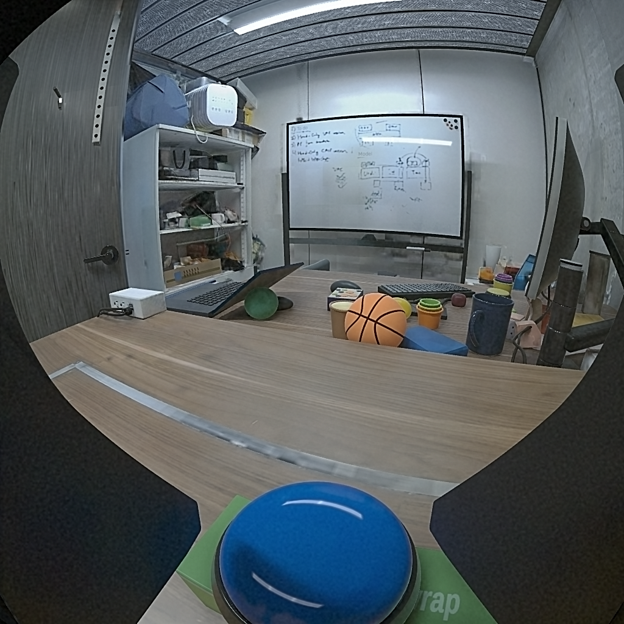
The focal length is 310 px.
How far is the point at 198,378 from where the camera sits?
1.238 feet

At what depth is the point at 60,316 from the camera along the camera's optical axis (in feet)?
3.681

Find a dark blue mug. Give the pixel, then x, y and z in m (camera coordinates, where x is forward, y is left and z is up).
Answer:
(482, 326), at (0.505, -0.313, -0.026)

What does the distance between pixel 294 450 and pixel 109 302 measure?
4.488 feet

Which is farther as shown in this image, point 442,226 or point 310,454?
point 442,226

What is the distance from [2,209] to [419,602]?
174.2 centimetres

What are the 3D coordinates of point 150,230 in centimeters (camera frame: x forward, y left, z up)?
(156.9, 92.9, 46.9)

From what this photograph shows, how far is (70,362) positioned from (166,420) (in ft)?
0.869

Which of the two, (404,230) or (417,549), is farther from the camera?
(404,230)

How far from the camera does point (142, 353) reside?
440mm

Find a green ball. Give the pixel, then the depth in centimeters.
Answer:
(255, 302), 69.3 centimeters

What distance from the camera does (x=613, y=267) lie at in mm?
826

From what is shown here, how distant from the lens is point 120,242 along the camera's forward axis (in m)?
1.196

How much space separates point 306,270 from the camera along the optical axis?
4.306 feet

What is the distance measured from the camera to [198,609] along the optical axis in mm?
112

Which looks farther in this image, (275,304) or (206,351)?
(275,304)

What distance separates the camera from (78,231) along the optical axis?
1079 millimetres

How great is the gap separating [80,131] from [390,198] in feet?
5.866

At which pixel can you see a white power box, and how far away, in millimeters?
(149, 298), 600 millimeters

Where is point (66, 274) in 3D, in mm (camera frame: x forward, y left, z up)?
(1097, 1128, 172)
